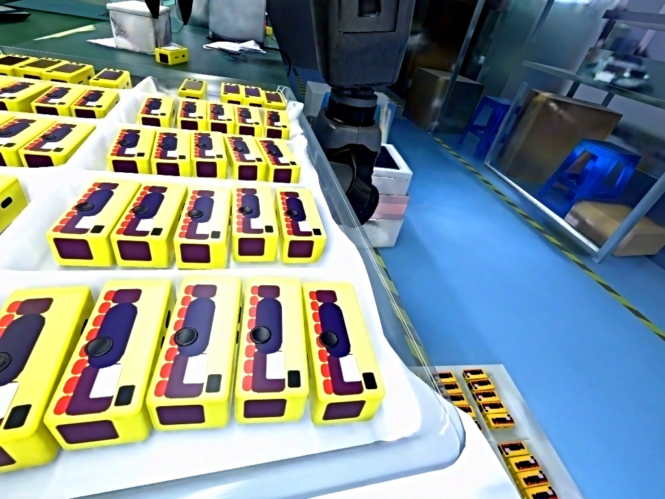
What distance is the spot at (134, 284) from the camera at?
A. 14.1 centimeters B. 29.5 centimeters C. 20.4 centimeters
A.
Say which is more distant from the camera: the spot at (164, 253) or the spot at (478, 480).
A. the spot at (164, 253) B. the spot at (478, 480)
A.
Please determine whether the spot at (317, 335) is closer to the camera than the spot at (193, 45).
A. No B. Yes
B.
Find the depth of the spot at (321, 86).
A. 1357.9 centimeters B. 751.9 centimeters C. 230.5 centimeters D. 416.3 centimeters
C.
Estimate how far from the lens the spot at (213, 270) is.
A. 23.9 centimeters B. 15.7 centimeters
B.
How far from the spot at (321, 86) is the spot at (134, 284)?
A. 245.4 centimeters B. 350.5 centimeters
A.
I want to know how far the spot at (213, 270) is from the spot at (164, 253).
A. 2.0 centimeters B. 3.6 centimeters
B.
